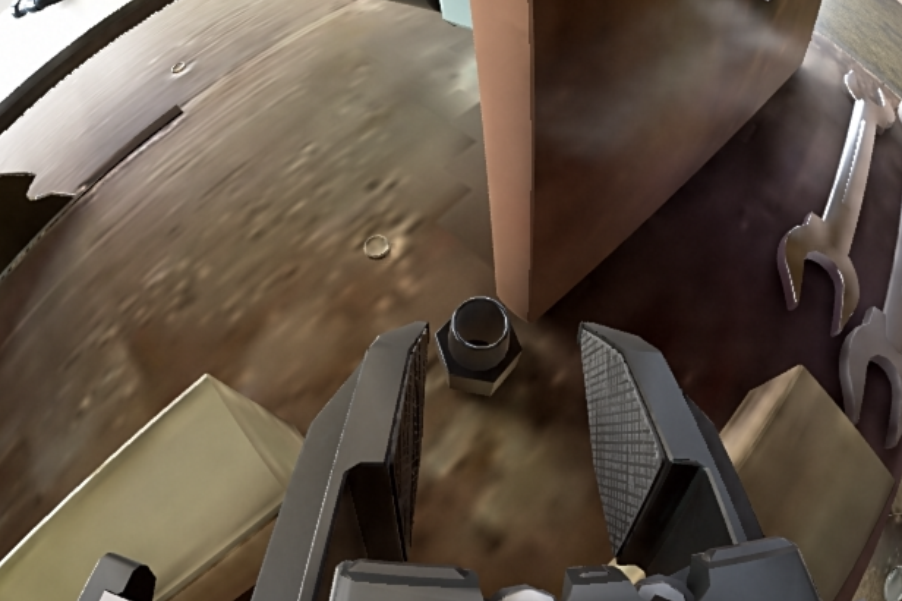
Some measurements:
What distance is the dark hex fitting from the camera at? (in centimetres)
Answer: About 12.3 centimeters from the camera.
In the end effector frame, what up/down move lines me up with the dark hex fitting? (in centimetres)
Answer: 1.8 centimeters down.
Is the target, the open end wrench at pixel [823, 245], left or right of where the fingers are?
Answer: Right.
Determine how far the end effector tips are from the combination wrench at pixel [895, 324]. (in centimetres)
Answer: 18.1 centimeters away.
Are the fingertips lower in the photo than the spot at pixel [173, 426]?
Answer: No.
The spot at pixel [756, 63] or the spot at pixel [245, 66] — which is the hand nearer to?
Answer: closer: the spot at pixel [756, 63]
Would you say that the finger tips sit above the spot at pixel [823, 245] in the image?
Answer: No.
